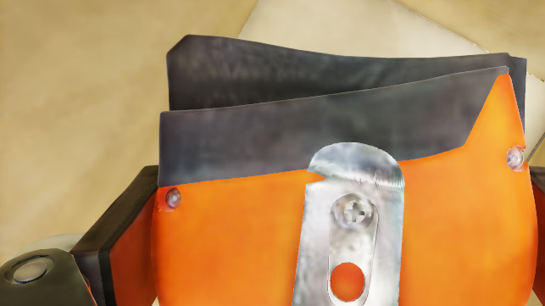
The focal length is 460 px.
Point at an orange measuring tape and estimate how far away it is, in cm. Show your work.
Pixel: (380, 158)
Edge pixels: (154, 206), (537, 228)
Apparent size = √((537 - 154)² + (228 - 206)²) = 384 px
True size ≈ 7.6 cm
Depth = focal length · true size / apparent size = 460 · 7.6 / 384 = 9.1 cm
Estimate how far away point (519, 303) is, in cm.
9.0
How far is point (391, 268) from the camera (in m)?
0.085
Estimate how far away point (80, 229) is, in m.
0.216
